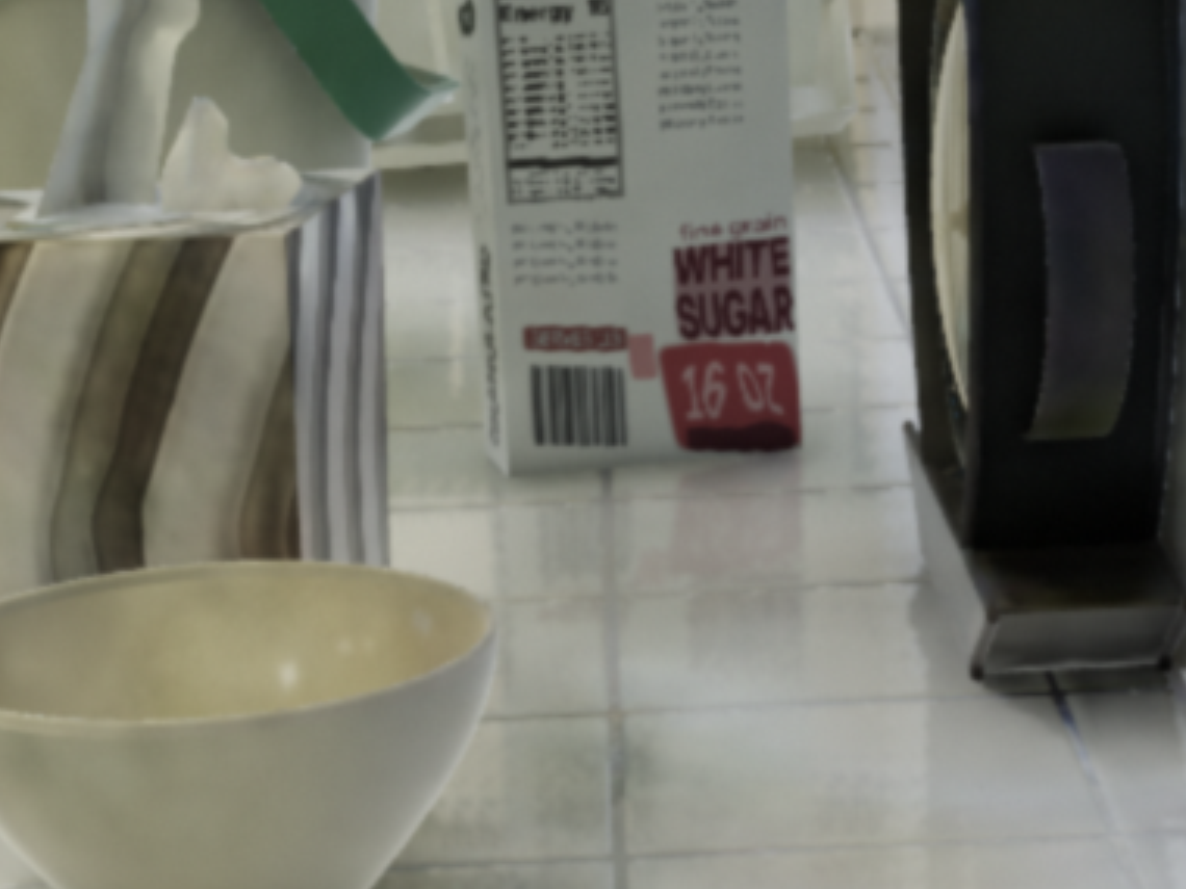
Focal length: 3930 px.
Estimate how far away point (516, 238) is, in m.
1.22
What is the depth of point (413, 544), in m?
1.16
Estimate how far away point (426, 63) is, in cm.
175.9
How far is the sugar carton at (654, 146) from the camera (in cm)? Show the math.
Actual size ≈ 10.1 cm
Opposite edges: (468, 159), (792, 137)
Apparent size = sqrt((792 - 468)^2 + (159 - 137)^2) = 325 px
Distance from the camera = focal length * actual size / apparent size = 3930 * 10.1 / 325 = 122.1 cm
